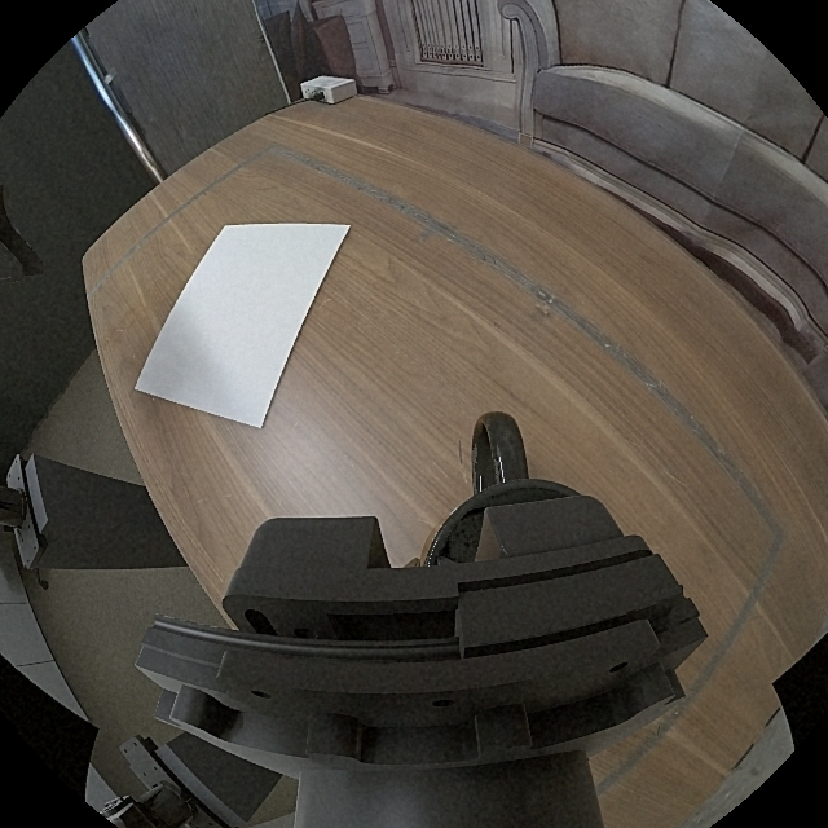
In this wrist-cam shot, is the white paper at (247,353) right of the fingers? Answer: no
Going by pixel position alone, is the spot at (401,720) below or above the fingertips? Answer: below
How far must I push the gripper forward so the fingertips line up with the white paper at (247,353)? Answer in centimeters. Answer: 24.0 centimeters
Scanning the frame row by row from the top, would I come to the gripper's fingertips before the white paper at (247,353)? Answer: no
